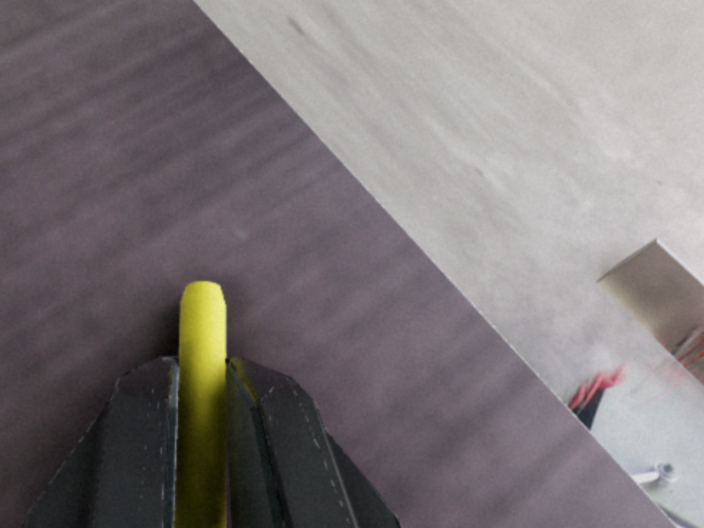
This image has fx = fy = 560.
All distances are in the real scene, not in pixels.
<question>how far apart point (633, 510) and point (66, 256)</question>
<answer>That's roughly 114 mm.</answer>
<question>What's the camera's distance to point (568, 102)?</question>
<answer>That's 1287 mm.</answer>
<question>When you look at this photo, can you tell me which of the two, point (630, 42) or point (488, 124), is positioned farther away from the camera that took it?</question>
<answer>It's point (630, 42).</answer>
